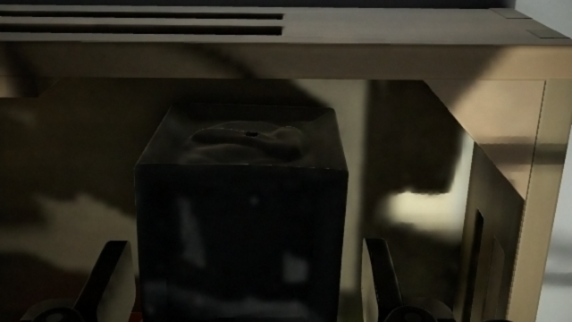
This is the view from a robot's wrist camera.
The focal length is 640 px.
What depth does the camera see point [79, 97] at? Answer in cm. Roughly 21.0 cm.
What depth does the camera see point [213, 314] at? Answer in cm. Roughly 17.8 cm.
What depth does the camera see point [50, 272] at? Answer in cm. Roughly 23.5 cm.
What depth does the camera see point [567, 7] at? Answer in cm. Roughly 20.4 cm.
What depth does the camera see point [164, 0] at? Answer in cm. Roughly 20.3 cm.
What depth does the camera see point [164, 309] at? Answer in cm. Roughly 17.7 cm.
